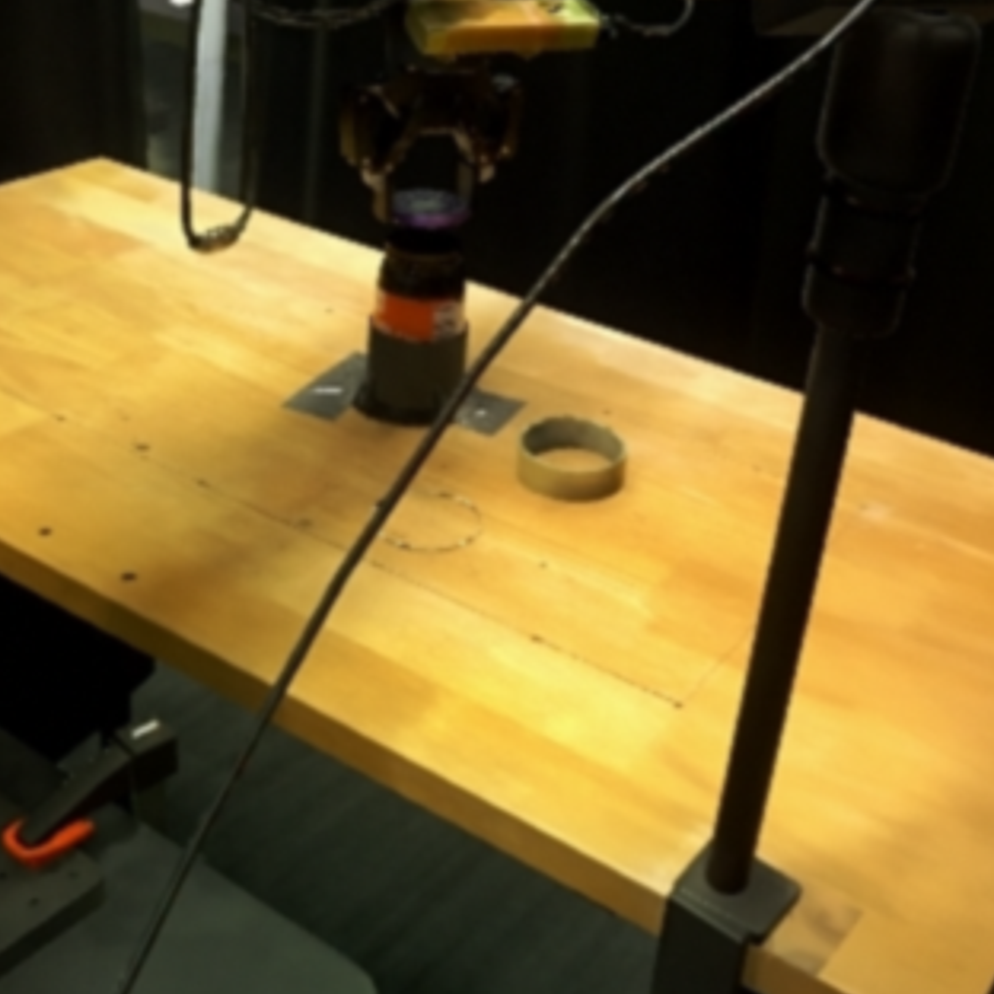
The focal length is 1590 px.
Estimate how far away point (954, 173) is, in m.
1.482
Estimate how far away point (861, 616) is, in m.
1.048
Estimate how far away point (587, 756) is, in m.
0.898
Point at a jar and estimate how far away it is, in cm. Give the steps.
Location: (431, 301)
Edges: (375, 285), (464, 285)
Apparent size = 464 - 375 = 89 px
Physical size ~ 6.8 cm
Depth = focal length * physical size / apparent size = 1590 * 6.8 / 89 = 121.5 cm
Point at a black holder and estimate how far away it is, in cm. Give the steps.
Location: (422, 377)
Edges: (407, 426), (410, 341)
Apparent size = sqrt((410 - 407)**2 + (426 - 341)**2) = 85 px
Physical size ~ 6.8 cm
Depth = focal length * physical size / apparent size = 1590 * 6.8 / 85 = 127.2 cm
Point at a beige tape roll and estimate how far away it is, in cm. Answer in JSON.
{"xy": [540, 431], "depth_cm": 121.0}
